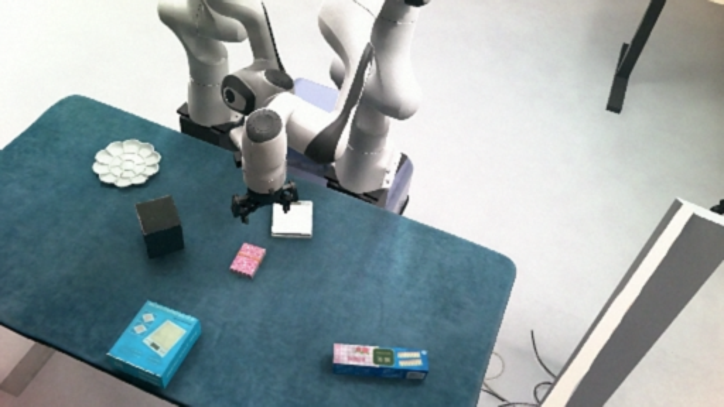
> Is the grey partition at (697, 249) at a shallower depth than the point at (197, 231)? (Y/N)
Y.
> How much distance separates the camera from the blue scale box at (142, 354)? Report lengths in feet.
About 4.9 feet.
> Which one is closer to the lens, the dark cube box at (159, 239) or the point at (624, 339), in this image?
The point at (624, 339).
